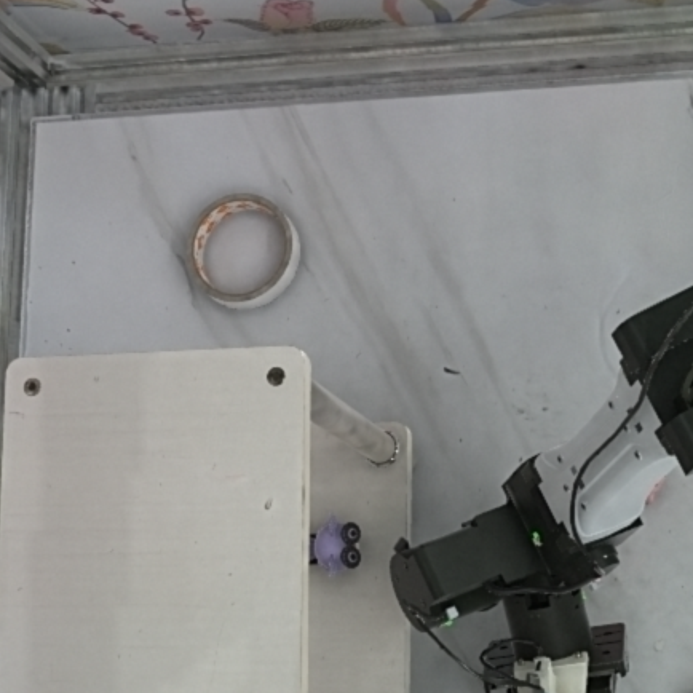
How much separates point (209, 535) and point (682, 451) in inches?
11.38

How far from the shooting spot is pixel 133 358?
3.703 ft

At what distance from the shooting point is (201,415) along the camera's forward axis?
1.110 m

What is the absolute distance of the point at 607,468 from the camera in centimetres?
108.7

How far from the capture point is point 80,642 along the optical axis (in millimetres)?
1101

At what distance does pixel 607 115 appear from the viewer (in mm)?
1451

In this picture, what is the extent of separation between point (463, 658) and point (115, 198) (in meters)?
0.485

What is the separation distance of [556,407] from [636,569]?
0.453ft

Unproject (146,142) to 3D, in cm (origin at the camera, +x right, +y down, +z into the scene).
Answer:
(-17.0, -17.3, 154.3)

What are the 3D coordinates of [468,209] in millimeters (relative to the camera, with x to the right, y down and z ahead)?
(98, -110, 1462)

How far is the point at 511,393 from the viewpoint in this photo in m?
1.424

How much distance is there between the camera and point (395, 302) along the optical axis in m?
1.461

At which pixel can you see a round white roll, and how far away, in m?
(265, 205), 1.478 m

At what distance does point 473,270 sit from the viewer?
1.451m
